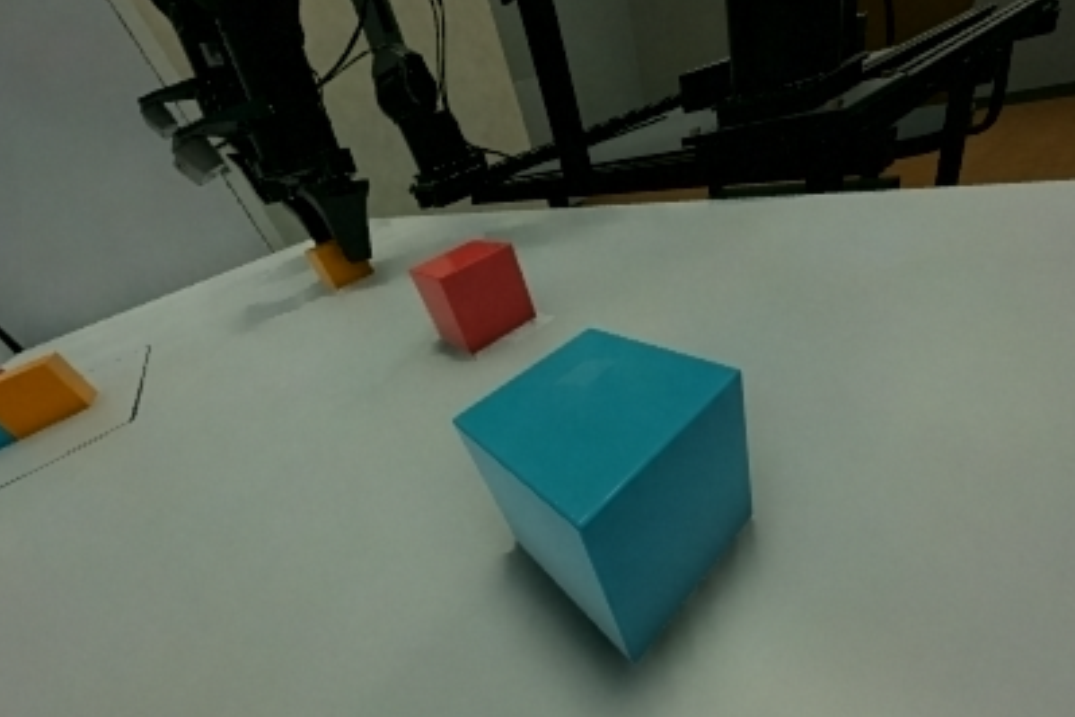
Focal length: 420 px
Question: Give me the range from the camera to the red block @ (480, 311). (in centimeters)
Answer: 19.6 cm.

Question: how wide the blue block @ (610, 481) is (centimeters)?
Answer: 5.5 cm.

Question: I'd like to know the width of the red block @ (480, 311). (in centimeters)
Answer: 5.2 cm.

